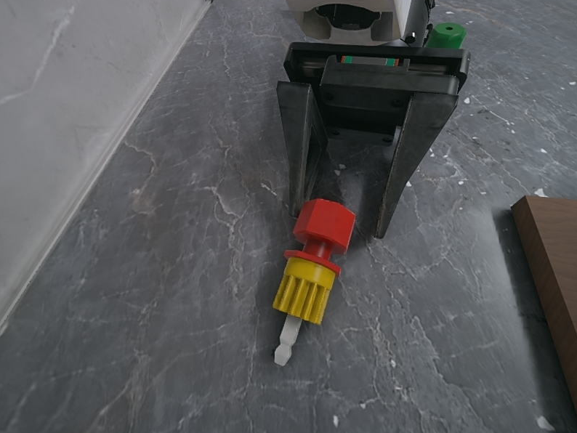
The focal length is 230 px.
| the red octagonal knob at (306, 274) distance from viewpoint | 11.7cm |
| Distance (the surface at (390, 266), the red octagonal knob at (306, 274)) | 5.9cm |
| the surface at (466, 319) depth from viewpoint | 11.8cm |
